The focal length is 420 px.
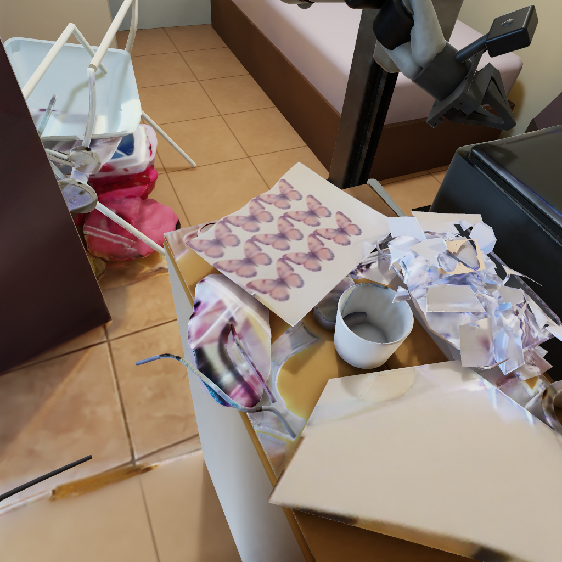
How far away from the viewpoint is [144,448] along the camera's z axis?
47.01 inches

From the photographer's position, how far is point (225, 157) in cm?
210.2

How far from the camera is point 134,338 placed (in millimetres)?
1413

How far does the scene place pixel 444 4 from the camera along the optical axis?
97.2cm

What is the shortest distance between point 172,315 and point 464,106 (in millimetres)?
1190

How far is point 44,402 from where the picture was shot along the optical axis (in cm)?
125.4

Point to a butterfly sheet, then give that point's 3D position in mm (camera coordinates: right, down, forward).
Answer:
(281, 257), at (0, -26, 470)

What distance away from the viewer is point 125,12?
4.602ft

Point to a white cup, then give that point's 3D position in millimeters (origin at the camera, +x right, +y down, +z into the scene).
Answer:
[353,343], at (68, 58, 397)

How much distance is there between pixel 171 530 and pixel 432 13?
1.193m

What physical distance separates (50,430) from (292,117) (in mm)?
1847

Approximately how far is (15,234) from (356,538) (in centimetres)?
102.8

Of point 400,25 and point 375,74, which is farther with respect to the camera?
point 375,74

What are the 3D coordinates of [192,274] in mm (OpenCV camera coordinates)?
(-103, -7, 494)

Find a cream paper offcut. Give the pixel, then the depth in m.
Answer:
(455, 245), 0.459 m

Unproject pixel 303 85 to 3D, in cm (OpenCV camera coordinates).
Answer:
(11.2, -95.9, 208.4)

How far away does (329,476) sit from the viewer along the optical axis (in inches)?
13.35

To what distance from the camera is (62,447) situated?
1.178 m

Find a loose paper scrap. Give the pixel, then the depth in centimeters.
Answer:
(483, 346), 40.4 centimeters

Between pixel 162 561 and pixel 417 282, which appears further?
pixel 162 561

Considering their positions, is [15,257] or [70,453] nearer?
[15,257]
